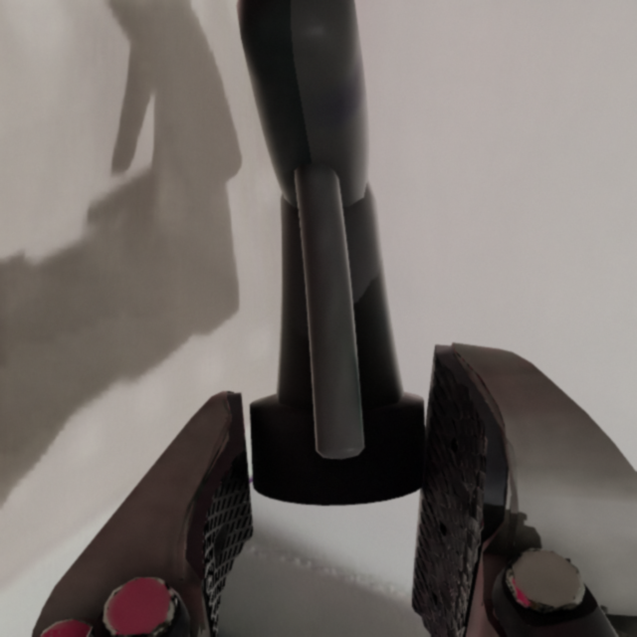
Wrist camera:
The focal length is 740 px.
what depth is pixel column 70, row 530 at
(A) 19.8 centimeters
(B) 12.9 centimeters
A
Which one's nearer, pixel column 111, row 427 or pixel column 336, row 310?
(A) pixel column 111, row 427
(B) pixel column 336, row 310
B
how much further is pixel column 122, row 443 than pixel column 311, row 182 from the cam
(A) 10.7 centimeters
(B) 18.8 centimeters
A
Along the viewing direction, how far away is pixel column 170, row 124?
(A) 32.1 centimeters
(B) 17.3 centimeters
B
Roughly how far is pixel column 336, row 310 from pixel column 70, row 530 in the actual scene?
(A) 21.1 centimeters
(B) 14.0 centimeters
B
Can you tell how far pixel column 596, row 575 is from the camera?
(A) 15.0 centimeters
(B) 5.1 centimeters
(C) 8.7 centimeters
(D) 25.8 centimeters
C
